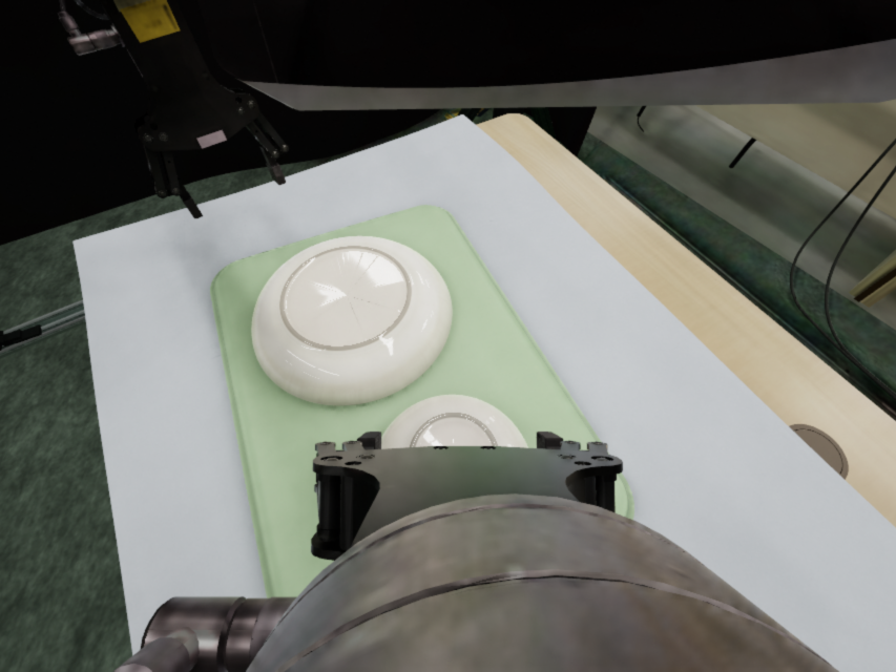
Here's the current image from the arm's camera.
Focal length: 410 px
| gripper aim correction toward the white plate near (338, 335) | Left: 9.2 cm, then up: 6.2 cm. |
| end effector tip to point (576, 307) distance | 25.7 cm. |
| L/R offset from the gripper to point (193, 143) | Left: 20.4 cm. |
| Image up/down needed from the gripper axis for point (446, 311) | Up. |
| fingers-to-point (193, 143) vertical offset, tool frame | Up: 21.2 cm. |
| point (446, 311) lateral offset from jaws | Left: 0.5 cm. |
